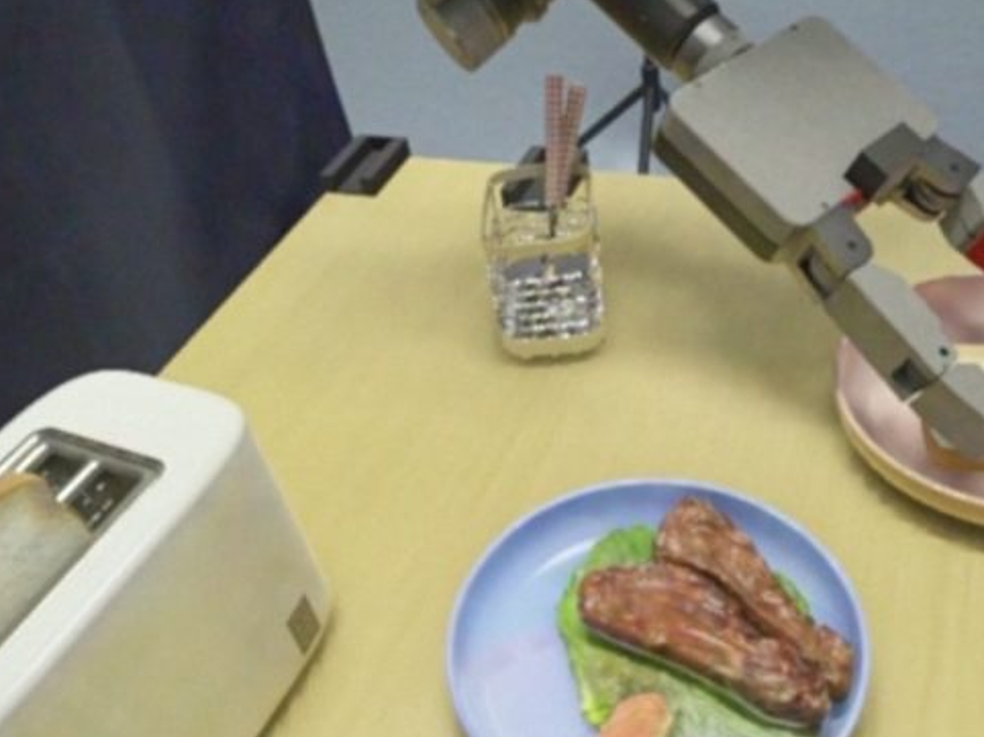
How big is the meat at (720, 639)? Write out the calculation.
True size ~ 13.6 cm
Opposite edges: (588, 572), (828, 695)
Size in the image = sqrt((828 - 588)**2 + (695 - 572)**2) = 270 px
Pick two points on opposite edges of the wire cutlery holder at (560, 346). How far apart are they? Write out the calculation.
True size ~ 7.7 cm
Opposite edges: (487, 266), (600, 254)
Size in the image = sqrt((600 - 487)**2 + (266 - 254)**2) = 114 px
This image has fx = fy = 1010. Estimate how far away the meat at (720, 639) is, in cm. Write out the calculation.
Depth = focal length * true size / size in the image = 1010 * 13.6 / 270 = 50.9 cm
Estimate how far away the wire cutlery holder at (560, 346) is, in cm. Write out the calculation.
Depth = focal length * true size / size in the image = 1010 * 7.7 / 114 = 68.2 cm
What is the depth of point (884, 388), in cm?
64.7
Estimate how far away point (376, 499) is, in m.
0.66
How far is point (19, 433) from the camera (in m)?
0.50
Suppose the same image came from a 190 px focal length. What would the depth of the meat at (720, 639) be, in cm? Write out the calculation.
Depth = focal length * true size / size in the image = 190 * 13.6 / 270 = 9.6 cm
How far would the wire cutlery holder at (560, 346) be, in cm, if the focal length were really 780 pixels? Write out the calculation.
Depth = focal length * true size / size in the image = 780 * 7.7 / 114 = 52.7 cm
